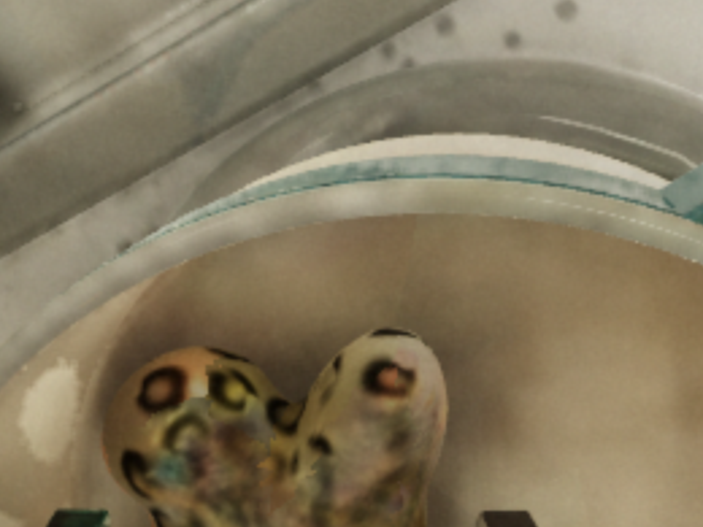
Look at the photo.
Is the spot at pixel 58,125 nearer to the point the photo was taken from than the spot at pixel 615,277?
No
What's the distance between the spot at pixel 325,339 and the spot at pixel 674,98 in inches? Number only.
2.4
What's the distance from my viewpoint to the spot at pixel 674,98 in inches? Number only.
6.4
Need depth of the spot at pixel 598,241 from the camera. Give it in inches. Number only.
6.1
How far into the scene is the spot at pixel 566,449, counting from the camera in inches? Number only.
6.4
